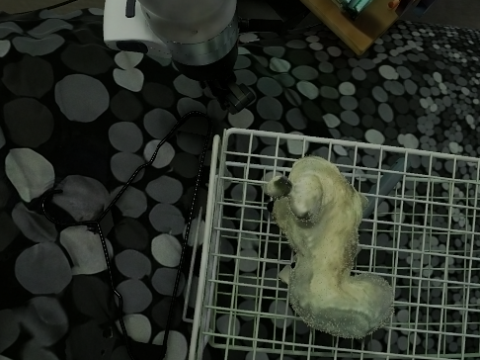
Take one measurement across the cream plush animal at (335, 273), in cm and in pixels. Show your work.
Actual size ≈ 16.9 cm
Opposite edges: (302, 158), (354, 338)
Size in the image = √((354 - 302)² + (338 - 158)²) = 187 px
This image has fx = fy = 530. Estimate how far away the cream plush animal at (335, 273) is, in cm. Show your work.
Depth = focal length · actual size / size in the image = 530 · 16.9 / 187 = 47.9 cm
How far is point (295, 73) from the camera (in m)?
0.95
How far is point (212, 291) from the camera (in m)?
0.68
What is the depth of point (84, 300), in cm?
82.1
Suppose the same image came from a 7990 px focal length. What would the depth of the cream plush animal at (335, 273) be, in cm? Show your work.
Depth = focal length · actual size / size in the image = 7990 · 16.9 / 187 = 722.1 cm
